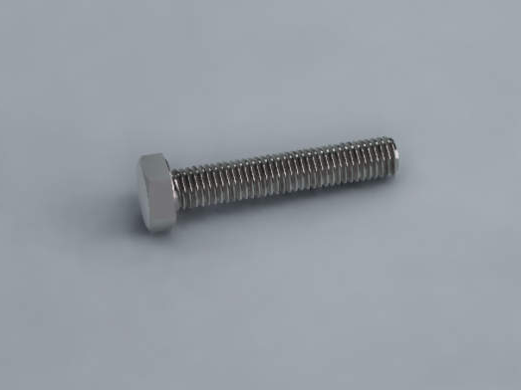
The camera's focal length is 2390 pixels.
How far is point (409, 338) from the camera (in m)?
0.528
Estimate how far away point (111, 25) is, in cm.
62.2
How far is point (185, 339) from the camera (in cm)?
53.2
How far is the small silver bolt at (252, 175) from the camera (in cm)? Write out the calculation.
Physical size ≈ 6.3 cm
Edge pixels: (138, 195), (397, 152)
Size in the image = √((397 - 138)² + (195 - 152)²) = 263 px
Distance = focal length · physical size / size in the image = 2390 · 6.3 / 263 = 57.3 cm
